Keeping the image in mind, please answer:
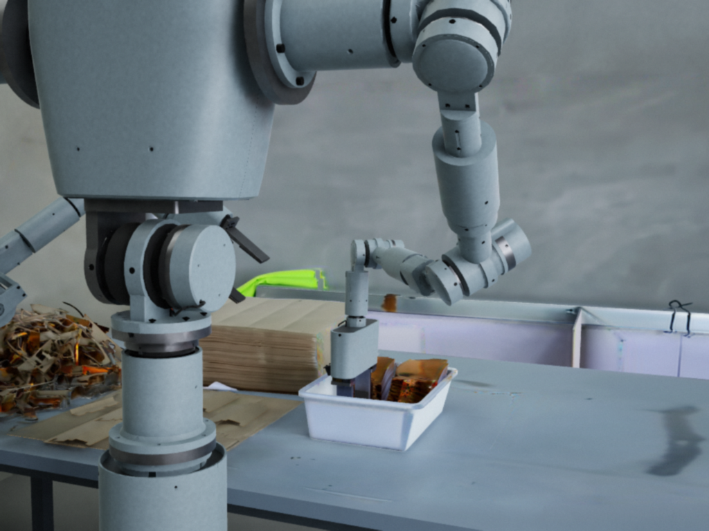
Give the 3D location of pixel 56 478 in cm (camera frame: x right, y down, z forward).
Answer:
(-52.5, 37.5, 138.3)

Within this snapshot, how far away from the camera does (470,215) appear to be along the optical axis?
95.9 cm

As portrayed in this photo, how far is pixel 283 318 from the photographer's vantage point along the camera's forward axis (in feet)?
6.09

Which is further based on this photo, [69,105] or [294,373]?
[294,373]

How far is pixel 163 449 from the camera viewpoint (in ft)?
3.12

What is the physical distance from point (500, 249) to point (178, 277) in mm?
439

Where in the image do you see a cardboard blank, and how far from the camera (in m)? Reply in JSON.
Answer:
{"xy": [208, 401], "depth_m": 1.621}

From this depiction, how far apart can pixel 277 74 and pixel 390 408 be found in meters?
0.69

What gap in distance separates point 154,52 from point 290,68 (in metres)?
0.15

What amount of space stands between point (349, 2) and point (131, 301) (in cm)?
43.6

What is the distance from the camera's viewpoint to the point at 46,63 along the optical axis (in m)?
0.92

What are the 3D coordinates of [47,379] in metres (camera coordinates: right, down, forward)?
(-0.658, 0.246, 1.683)

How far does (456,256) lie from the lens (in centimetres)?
108.3

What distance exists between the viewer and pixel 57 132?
92.3cm

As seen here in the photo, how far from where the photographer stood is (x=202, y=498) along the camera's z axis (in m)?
0.97

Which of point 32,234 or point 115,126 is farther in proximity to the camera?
point 32,234

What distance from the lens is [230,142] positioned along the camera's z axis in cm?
89.2

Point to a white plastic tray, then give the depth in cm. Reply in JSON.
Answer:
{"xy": [381, 424], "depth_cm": 137.2}

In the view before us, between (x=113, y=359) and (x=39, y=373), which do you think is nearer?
(x=39, y=373)
